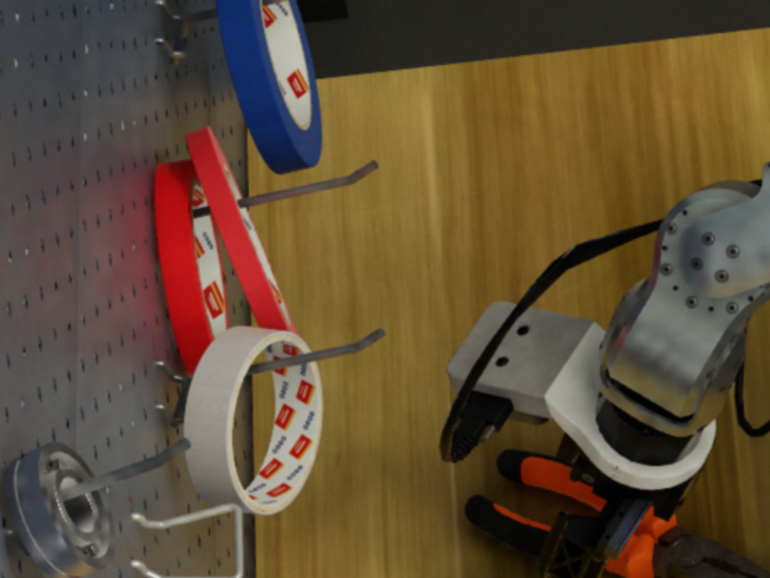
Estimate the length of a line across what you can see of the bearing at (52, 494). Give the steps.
Actual size ≈ 4.7 cm
Edge pixels: (32, 449), (88, 575)
Apparent size = √((88 − 32)² + (575 − 449)²) = 138 px
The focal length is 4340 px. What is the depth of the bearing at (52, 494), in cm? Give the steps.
Depth = focal length × actual size ÷ apparent size = 4340 × 4.7 ÷ 138 = 147.8 cm
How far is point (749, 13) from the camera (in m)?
3.17
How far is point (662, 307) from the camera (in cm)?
187.3
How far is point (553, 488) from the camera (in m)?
2.08
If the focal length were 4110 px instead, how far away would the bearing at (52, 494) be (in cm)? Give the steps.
Depth = focal length × actual size ÷ apparent size = 4110 × 4.7 ÷ 138 = 140.0 cm
